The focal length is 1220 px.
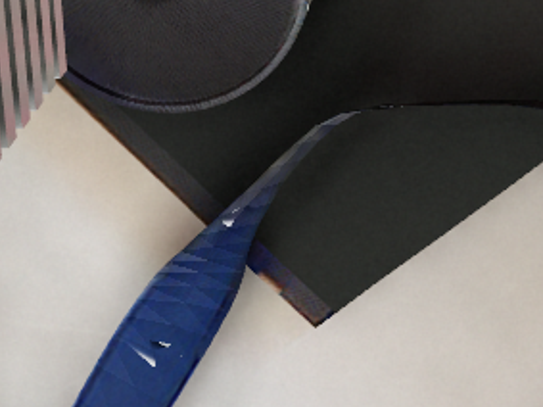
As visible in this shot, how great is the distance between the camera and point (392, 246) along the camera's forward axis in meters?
0.241

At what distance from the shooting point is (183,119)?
0.770 feet

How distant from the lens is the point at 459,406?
0.258 m

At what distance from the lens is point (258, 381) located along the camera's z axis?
262mm

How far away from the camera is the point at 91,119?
24.0 cm

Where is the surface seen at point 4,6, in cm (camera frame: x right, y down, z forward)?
(-2.2, -1.6, 10.3)

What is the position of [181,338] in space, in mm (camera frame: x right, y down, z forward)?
(-18, 27, 245)

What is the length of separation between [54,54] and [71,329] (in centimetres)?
15.2

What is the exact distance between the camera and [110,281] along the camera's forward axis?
0.256 m

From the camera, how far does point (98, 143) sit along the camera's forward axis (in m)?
0.242

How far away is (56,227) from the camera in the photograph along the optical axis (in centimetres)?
25.2

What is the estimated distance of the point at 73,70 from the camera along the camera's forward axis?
20.9 cm

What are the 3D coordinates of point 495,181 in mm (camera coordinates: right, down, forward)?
(43, -4, 231)
